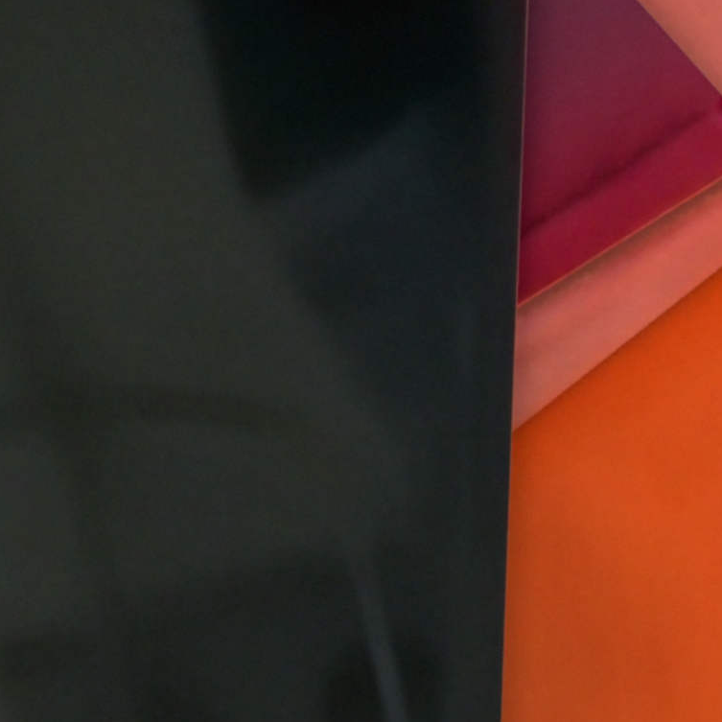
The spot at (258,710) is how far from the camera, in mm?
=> 94 mm or so.
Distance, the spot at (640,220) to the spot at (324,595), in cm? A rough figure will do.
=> approx 6 cm
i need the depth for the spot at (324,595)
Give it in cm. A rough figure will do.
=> Roughly 9 cm.
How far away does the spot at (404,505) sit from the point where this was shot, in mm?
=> Its depth is about 94 mm.
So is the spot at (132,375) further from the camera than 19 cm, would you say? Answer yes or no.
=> No.
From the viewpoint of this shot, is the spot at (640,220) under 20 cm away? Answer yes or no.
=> Yes.
